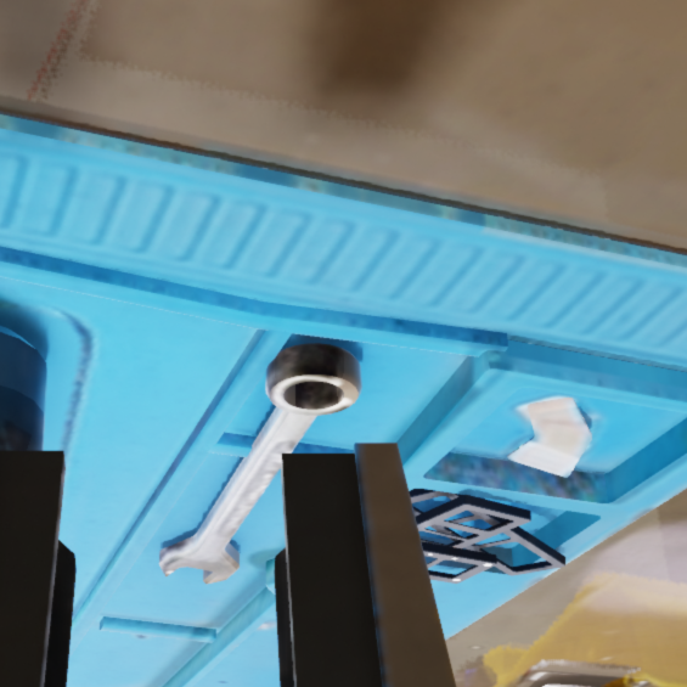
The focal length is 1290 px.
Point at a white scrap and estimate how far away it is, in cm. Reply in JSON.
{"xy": [573, 437], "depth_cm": 22.4}
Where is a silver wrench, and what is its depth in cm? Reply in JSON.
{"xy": [303, 378], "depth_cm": 19.9}
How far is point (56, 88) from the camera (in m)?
0.16
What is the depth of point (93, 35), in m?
0.15
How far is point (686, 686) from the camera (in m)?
0.38
